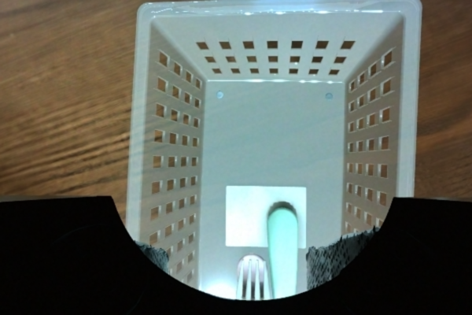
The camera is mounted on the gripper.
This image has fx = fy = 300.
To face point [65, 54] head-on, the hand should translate 14.5cm left and 11.8cm up.
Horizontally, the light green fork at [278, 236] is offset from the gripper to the right.
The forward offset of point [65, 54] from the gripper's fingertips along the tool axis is 15.1cm.
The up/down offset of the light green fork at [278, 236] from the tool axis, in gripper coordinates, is 2.0cm down.
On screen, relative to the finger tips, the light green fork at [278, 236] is higher.
